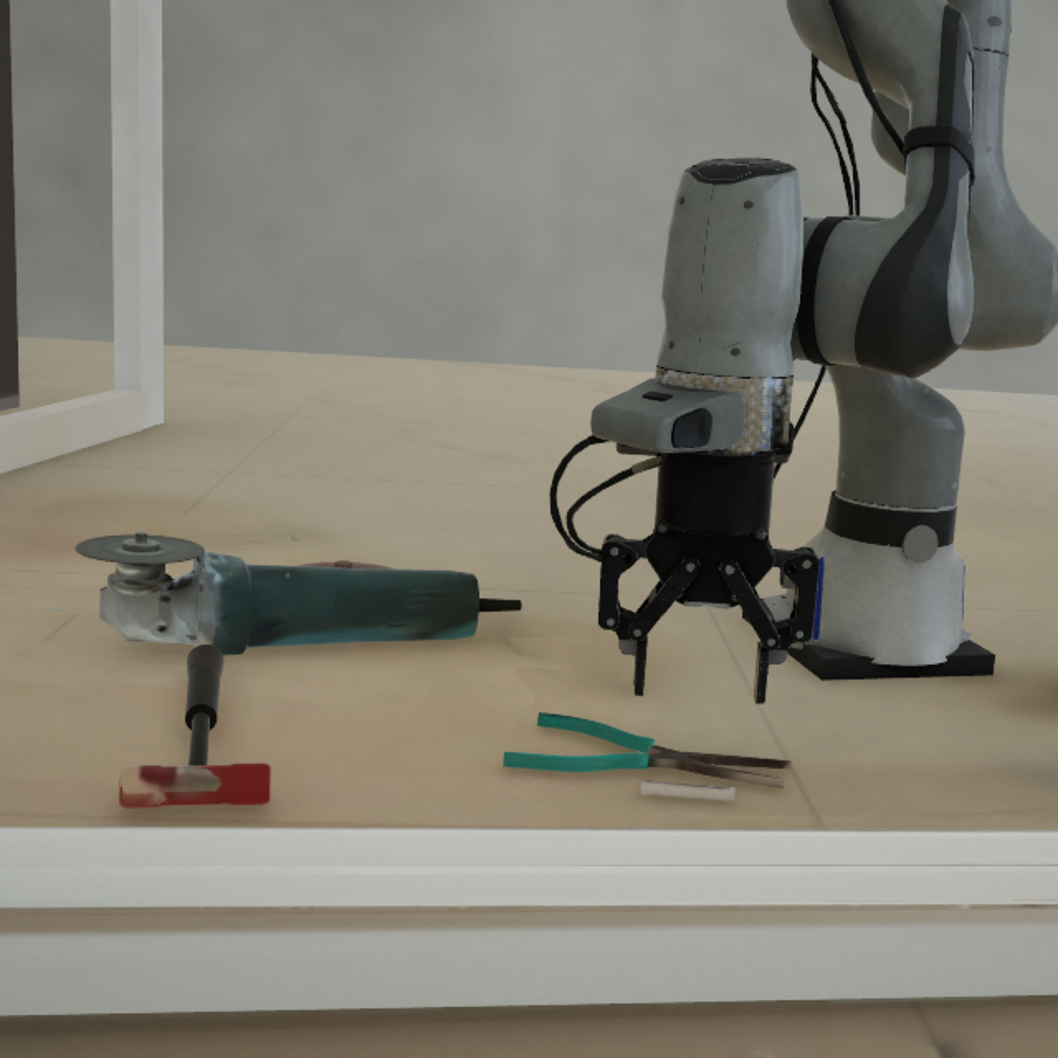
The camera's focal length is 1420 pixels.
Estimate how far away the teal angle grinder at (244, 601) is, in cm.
120.9
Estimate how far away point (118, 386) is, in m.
2.337
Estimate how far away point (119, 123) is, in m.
2.251
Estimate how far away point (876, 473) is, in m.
1.251
